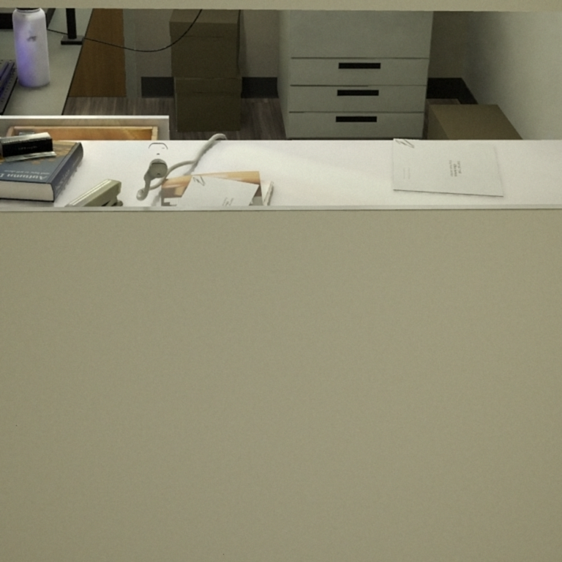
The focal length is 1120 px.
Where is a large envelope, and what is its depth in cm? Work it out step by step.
Pixel: (454, 162)
Edges: (392, 164), (498, 170)
Span in the image = √((498 - 392)² + (170 - 164)²) = 106 px
True span ≈ 23.7 cm
Depth = focal length × true span / span in the image = 1120 × 23.7 / 106 = 250.4 cm
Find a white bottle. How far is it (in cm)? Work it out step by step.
Pixel: (34, 28)
Edges: (28, 10), (34, 87)
Span in the image = √((34 - 28)² + (87 - 10)²) = 77 px
True span ≈ 21.5 cm
Depth = focal length × true span / span in the image = 1120 × 21.5 / 77 = 312.7 cm
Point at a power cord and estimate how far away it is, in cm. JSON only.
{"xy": [154, 168], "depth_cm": 203.0}
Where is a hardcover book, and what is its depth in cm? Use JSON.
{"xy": [22, 180], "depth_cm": 231.0}
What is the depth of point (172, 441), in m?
2.313
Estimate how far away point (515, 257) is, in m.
2.157
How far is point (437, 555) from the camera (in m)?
2.513
